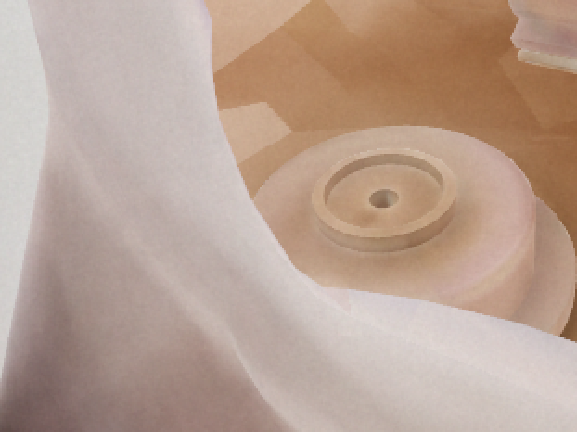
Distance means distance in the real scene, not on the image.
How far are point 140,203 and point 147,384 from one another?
0.247 feet

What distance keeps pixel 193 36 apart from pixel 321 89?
0.20 m

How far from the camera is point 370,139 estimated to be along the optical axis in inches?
7.92

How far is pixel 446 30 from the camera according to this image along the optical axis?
10.95 inches

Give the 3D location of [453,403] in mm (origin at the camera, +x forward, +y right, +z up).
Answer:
(67, 12, -14)

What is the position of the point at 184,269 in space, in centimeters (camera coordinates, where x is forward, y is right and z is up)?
(11.6, -1.3, -0.7)

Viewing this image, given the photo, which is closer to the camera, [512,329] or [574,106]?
[512,329]

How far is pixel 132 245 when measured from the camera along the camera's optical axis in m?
0.16

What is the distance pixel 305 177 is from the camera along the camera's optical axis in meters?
0.20

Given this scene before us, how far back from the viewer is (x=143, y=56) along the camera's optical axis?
85 millimetres

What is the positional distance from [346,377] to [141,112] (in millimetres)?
35

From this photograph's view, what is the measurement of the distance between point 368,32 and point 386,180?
0.394ft

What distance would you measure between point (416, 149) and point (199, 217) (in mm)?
112

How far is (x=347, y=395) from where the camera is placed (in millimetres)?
82

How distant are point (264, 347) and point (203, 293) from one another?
0.03 m

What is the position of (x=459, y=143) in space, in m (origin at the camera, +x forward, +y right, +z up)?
(0.195, 0.035, 0.015)

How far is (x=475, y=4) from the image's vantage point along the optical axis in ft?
0.97

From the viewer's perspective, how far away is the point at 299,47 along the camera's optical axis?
11.47 inches

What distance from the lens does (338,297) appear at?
0.145 ft
